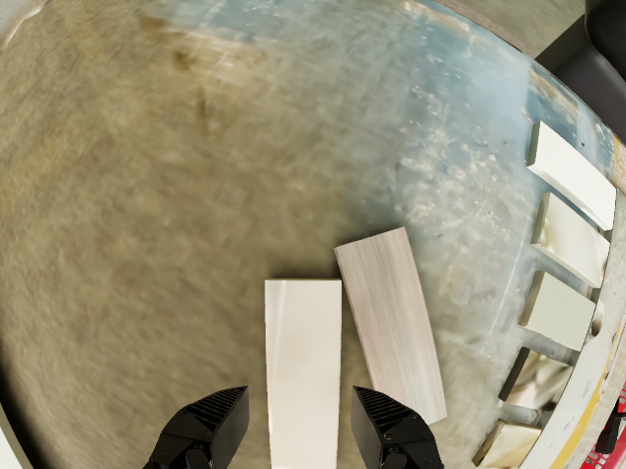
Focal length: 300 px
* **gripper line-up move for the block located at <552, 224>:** Right: 8.0 inches and up: 4.3 inches
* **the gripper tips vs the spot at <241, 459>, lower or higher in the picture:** Higher
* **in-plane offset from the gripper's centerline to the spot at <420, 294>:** Right: 3.0 inches and up: 2.4 inches
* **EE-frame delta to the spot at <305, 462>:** Right: 0.1 inches, down: 2.5 inches and forward: 0.8 inches
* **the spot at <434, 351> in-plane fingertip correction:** Right: 3.5 inches and up: 0.9 inches
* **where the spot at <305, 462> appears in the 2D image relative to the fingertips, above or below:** Below
